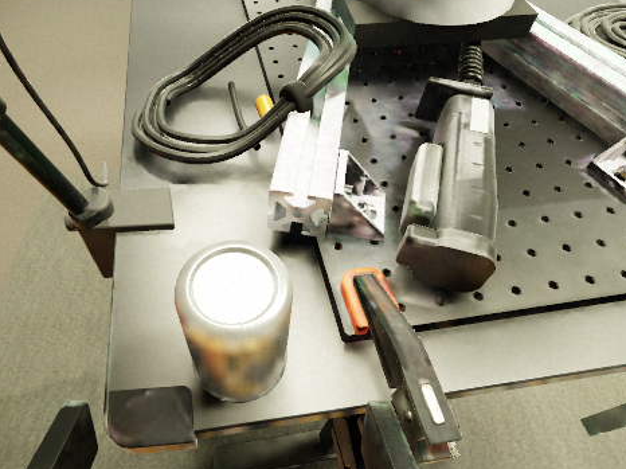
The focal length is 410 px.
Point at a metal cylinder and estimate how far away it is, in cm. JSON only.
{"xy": [242, 344], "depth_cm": 16.8}
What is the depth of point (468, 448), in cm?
104.9
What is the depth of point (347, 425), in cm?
28.0
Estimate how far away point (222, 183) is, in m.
0.33
